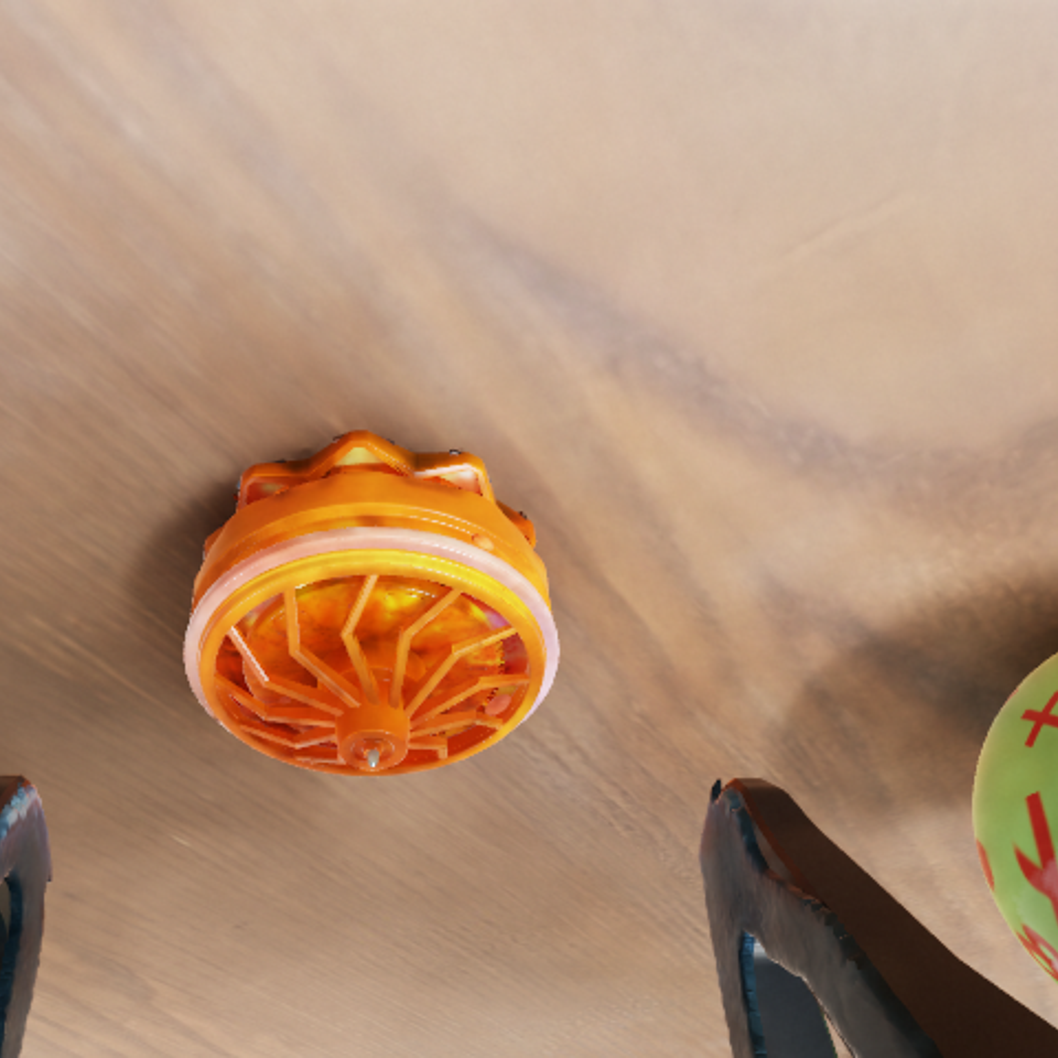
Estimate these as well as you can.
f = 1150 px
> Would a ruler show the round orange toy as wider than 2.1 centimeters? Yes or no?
Yes.
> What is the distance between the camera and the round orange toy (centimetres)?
14.9 centimeters.
